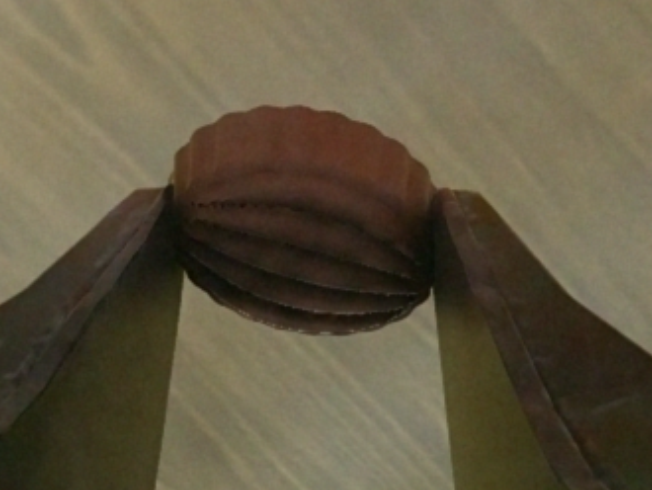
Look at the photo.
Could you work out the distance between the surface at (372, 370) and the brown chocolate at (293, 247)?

18.7 cm

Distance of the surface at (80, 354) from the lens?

9.9 cm

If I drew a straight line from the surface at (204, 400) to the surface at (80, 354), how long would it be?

23.5 cm

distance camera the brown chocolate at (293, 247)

13.8 cm

